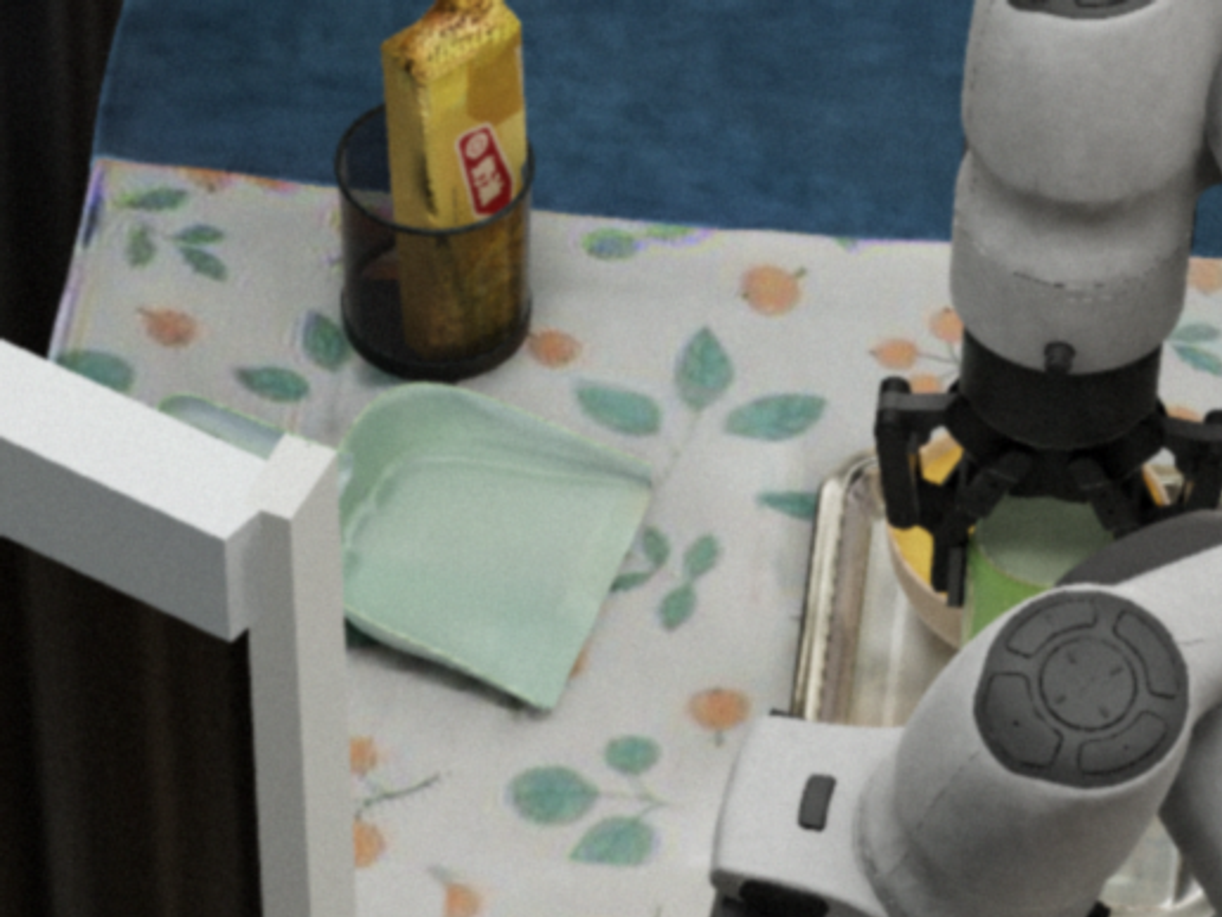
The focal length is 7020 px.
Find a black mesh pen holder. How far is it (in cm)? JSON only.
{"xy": [389, 313], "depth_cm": 294.2}
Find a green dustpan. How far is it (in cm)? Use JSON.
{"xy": [429, 527], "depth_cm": 291.2}
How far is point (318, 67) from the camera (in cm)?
309.0
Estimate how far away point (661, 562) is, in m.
2.909
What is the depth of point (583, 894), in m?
2.793
